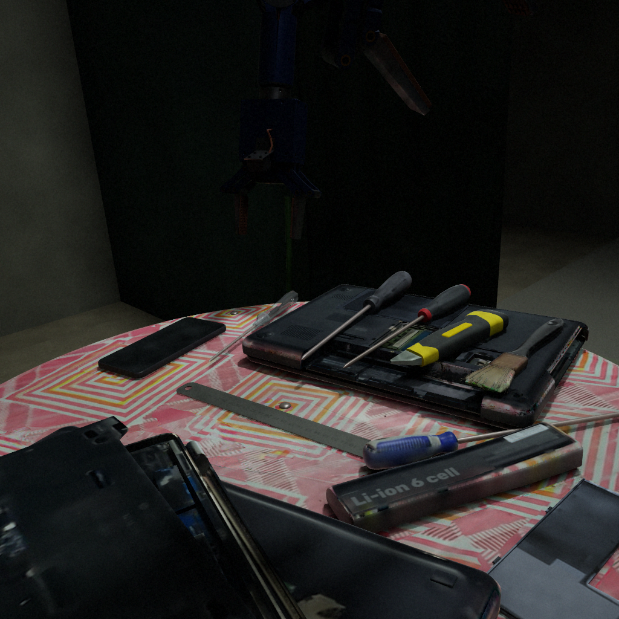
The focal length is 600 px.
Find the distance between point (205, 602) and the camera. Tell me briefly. Maybe 31.4 cm.
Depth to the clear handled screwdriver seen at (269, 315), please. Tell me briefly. Close to 82.1 cm.
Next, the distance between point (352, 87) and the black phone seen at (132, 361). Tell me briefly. roughly 88.6 cm
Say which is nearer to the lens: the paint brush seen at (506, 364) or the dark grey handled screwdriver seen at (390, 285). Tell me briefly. Should be the paint brush.
